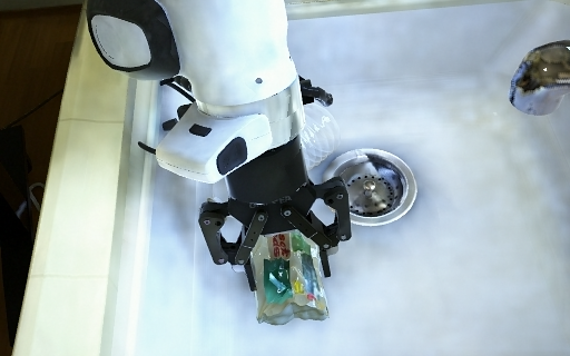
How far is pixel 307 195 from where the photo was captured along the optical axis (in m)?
0.56

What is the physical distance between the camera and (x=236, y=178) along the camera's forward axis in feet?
1.74

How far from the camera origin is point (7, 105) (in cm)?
185.1

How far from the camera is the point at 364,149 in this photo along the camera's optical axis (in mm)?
760

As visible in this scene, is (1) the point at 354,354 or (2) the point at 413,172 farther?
(2) the point at 413,172

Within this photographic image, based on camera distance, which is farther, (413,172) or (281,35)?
(413,172)

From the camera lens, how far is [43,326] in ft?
1.43

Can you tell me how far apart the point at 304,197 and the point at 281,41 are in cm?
15.4

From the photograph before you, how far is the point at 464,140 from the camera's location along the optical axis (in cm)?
75.9

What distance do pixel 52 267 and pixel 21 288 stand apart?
0.95 metres

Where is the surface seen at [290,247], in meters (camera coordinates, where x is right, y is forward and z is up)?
(0.005, 0.636, -0.072)

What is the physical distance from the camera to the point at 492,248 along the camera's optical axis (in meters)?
0.67

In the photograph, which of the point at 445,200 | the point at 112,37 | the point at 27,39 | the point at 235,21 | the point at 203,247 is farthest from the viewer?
the point at 27,39

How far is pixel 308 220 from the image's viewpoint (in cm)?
59.1

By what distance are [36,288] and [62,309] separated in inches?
1.06

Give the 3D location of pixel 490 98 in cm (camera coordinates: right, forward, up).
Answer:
(25.7, 77.3, 10.0)

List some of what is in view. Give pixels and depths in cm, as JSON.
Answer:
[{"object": "sink drain strainer", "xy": [367, 194], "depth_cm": 73.4}, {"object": "tap spout", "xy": [539, 91], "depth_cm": 29.9}]

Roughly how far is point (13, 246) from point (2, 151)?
295 mm
